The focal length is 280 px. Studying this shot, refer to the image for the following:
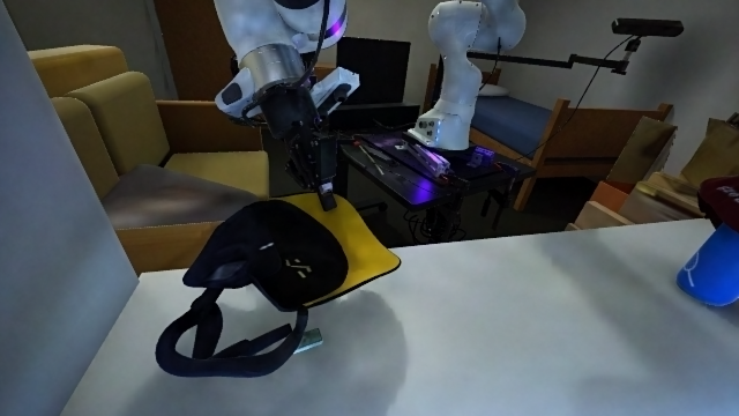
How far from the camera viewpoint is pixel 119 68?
140.8 cm

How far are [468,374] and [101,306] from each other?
0.434m

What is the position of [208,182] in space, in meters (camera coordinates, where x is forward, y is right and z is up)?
(1.187, -0.678, 0.109)

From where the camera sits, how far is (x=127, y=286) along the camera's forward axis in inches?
14.83

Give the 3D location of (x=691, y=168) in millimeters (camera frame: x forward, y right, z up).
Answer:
(1380, 1572, 195)

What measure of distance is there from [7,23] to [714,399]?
2.643 feet

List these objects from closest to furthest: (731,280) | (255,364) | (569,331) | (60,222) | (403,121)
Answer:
(255,364) < (60,222) < (569,331) < (731,280) < (403,121)

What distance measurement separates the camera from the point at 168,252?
0.632 metres

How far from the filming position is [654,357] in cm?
36.9

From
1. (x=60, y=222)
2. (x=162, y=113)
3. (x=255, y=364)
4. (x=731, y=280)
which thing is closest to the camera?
(x=255, y=364)

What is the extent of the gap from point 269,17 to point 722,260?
0.747 meters

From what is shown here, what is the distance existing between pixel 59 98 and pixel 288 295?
1.169m

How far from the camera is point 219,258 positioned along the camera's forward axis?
12.20 inches

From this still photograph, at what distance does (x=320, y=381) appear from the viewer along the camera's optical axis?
31.0 cm

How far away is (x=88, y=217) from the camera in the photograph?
314 mm

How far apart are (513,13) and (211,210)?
1.071 metres

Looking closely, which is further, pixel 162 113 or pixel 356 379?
pixel 162 113

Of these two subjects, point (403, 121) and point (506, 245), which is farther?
point (403, 121)

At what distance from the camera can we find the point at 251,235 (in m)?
0.330

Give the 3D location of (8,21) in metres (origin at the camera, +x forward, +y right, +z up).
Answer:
(0.237, -0.303, 0.157)

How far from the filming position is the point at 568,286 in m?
0.469

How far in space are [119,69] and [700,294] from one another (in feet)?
7.160

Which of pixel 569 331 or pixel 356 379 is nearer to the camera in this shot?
pixel 356 379
